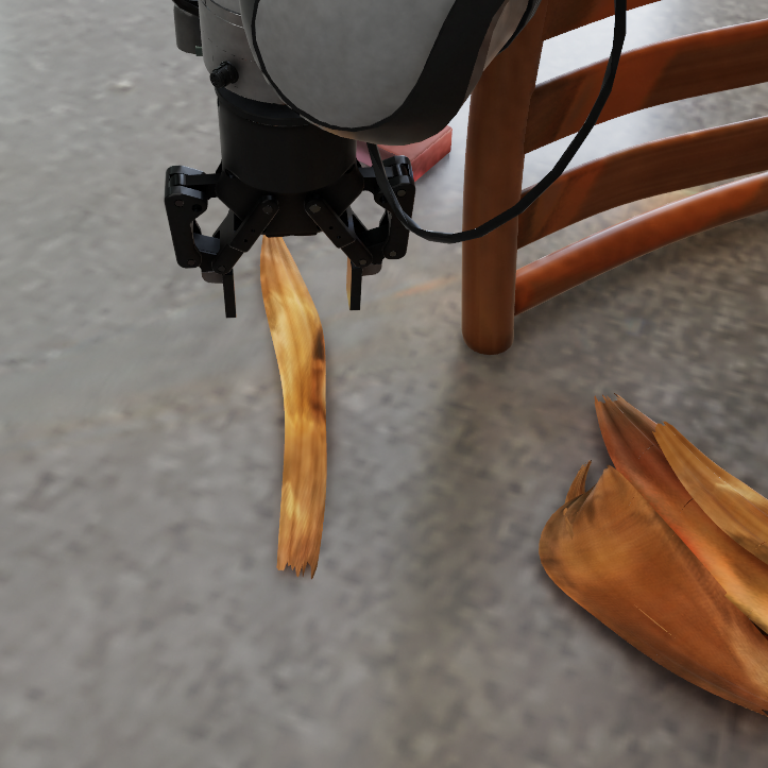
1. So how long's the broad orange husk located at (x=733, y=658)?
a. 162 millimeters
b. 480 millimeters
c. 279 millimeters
a.
